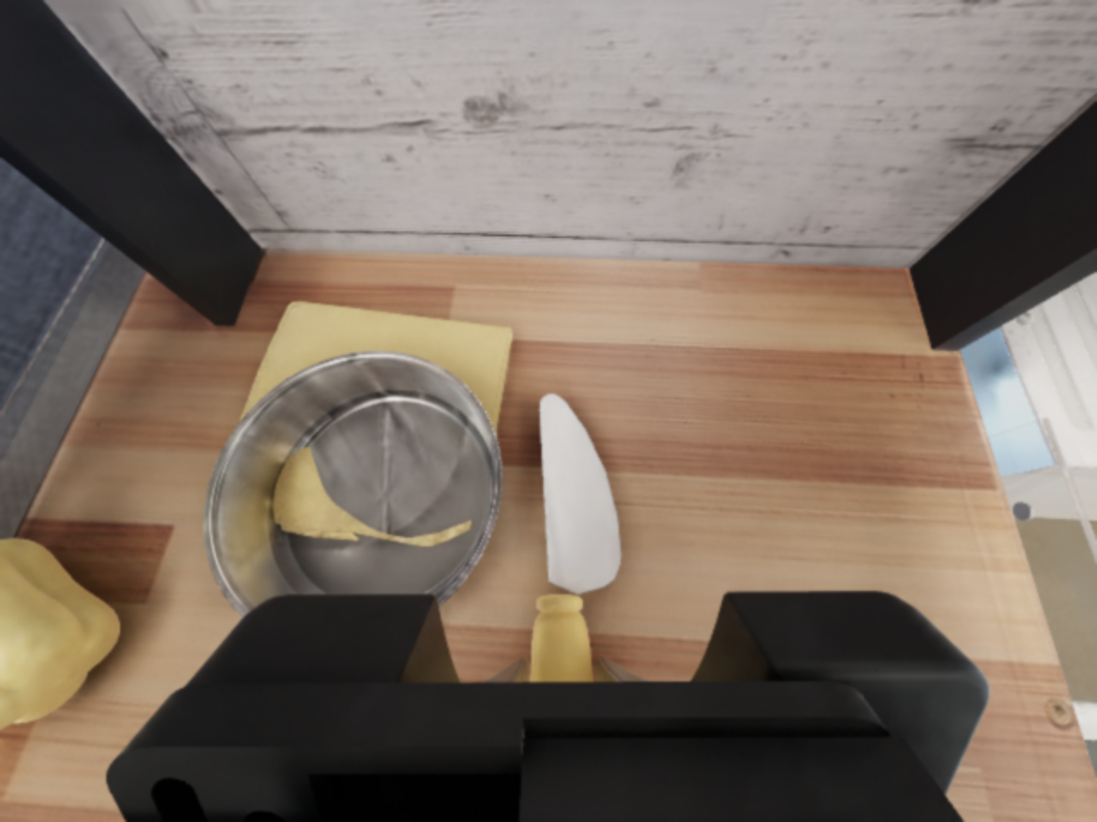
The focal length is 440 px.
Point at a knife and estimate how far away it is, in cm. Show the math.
Location: (581, 495)
Endpoints: (576, 418), (585, 592)
Apparent size = √((585 − 576)² + (592 − 418)²) = 174 px
Real size ≈ 6.4 cm
Depth = focal length × real size / apparent size = 440 × 6.4 / 174 = 16.2 cm
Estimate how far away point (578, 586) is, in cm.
14.8
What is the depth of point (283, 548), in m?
0.17
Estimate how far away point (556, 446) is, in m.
0.17
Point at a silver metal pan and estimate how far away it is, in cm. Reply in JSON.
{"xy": [396, 446], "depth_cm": 18.1}
